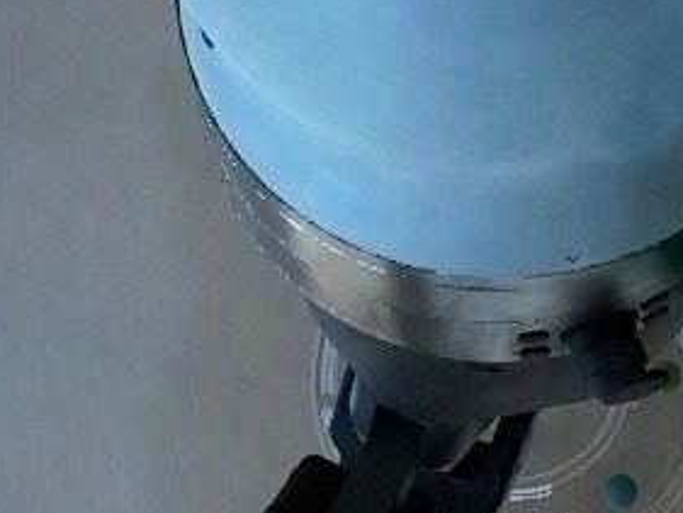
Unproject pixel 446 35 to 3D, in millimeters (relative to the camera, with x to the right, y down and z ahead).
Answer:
(11, -23, 285)

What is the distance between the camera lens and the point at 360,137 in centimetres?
31.8

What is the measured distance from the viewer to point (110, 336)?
609 millimetres

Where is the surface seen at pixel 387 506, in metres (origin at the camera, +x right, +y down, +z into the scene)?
(0.008, 0.043, 0.471)

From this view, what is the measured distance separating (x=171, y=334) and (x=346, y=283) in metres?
0.23

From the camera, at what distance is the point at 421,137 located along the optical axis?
1.023 feet

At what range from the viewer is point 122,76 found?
2.052ft

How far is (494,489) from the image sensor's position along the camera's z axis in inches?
19.78

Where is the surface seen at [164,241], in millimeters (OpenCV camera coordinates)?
(-39, -3, 614)

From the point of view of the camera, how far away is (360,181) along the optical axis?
34.6 cm

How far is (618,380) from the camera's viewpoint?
0.39m

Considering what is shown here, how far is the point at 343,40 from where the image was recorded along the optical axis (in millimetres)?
292

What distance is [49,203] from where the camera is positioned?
618 millimetres
